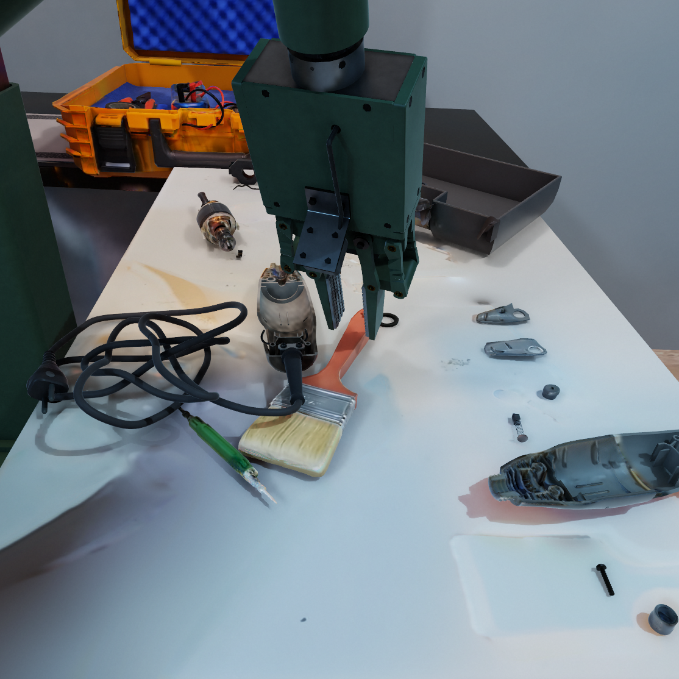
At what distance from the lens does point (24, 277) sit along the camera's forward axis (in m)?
0.806

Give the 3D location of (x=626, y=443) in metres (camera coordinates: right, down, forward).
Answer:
(0.196, 0.071, 0.402)

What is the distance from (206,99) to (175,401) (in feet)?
2.226

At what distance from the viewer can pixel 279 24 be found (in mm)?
269

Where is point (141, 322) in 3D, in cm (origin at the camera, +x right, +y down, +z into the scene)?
(-15.2, -1.3, 44.4)

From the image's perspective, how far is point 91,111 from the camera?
2.798ft

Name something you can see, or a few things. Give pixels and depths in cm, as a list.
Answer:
- dark grey power cord (53, 381): 41.5 cm
- dark open box (489, 187): 83.2 cm
- motor armature (219, 218): 63.8 cm
- green screwdriver (217, 442): 38.9 cm
- red handled paint brush (311, 438): 38.9 cm
- grey power tool housing (298, 339): 47.8 cm

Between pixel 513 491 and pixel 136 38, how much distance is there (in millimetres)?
1136

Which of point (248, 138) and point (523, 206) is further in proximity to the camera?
point (523, 206)

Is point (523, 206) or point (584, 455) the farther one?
point (523, 206)

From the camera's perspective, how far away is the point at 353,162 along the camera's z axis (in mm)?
316

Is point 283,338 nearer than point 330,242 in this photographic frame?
No

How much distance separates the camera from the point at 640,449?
0.405 meters

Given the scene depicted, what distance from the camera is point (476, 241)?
26.17 inches

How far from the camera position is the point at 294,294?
552 millimetres

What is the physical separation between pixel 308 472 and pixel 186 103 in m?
0.706

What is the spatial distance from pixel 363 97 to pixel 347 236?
0.111 metres

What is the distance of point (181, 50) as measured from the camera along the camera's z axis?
3.739ft
